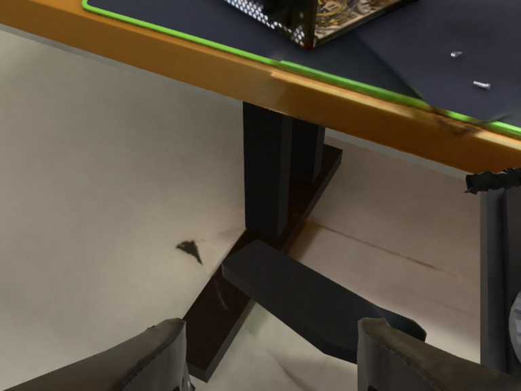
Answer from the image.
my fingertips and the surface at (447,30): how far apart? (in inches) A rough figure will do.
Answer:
16 in
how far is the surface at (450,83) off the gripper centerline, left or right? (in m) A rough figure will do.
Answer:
Right: 0.13 m
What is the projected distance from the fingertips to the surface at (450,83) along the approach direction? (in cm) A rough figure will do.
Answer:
32 cm
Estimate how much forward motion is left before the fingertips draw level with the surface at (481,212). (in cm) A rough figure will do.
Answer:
20 cm
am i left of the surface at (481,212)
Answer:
Yep
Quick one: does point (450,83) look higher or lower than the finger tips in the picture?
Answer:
Higher
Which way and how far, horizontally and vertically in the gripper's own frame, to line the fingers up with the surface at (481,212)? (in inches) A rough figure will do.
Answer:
Right: 5 in, down: 2 in
